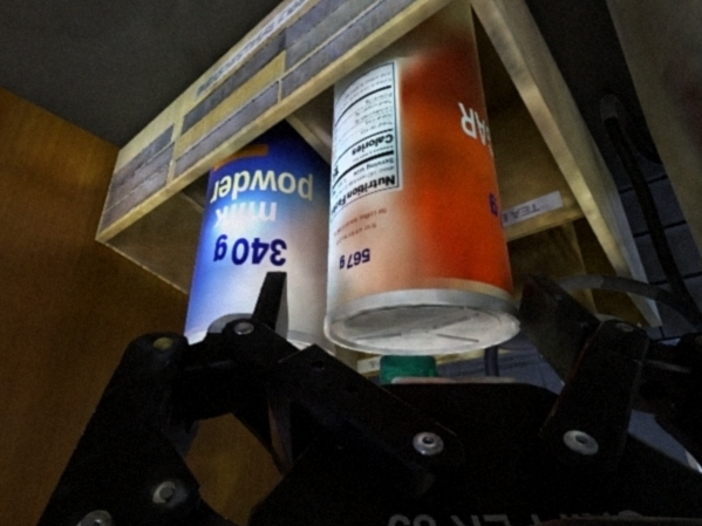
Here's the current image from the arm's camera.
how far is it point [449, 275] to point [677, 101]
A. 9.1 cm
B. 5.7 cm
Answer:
A. 9.1 cm
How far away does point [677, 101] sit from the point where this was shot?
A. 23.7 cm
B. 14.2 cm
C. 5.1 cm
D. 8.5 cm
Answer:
B. 14.2 cm
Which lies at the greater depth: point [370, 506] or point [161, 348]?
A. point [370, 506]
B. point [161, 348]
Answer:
B. point [161, 348]
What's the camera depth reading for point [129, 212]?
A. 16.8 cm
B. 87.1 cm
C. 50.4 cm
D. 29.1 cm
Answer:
D. 29.1 cm
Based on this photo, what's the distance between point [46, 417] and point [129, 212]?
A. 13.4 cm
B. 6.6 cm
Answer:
A. 13.4 cm
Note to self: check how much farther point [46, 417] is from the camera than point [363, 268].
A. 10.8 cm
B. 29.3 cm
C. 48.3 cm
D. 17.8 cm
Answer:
A. 10.8 cm
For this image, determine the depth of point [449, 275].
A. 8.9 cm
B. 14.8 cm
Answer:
B. 14.8 cm
